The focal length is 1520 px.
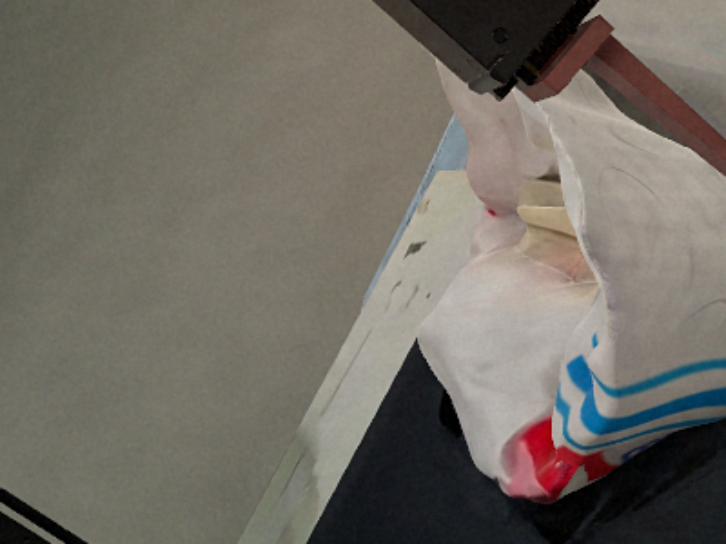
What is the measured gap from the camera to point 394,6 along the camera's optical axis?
0.461 meters

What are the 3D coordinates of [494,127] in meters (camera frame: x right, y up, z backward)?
(0.060, 0.066, -0.697)

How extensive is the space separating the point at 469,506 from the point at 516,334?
77 mm

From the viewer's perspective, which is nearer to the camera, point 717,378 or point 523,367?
point 717,378

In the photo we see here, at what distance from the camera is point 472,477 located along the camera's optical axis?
656 millimetres

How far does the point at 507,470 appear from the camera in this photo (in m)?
0.616

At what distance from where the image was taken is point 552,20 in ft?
1.450

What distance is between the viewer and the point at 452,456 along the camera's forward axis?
26.49 inches

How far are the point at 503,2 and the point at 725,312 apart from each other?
16.0cm

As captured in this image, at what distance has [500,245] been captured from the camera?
0.711m

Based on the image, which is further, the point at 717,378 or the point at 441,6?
the point at 717,378

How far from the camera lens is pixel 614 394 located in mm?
535

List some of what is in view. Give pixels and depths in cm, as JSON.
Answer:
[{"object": "white plastic bag", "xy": [677, 303], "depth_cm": 53.0}]

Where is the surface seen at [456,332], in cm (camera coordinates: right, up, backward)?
(4.0, -2.6, -64.8)

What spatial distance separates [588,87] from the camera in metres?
0.647

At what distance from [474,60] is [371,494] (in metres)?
0.301

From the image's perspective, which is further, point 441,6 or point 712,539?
point 712,539

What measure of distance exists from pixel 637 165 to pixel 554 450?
12.0 cm
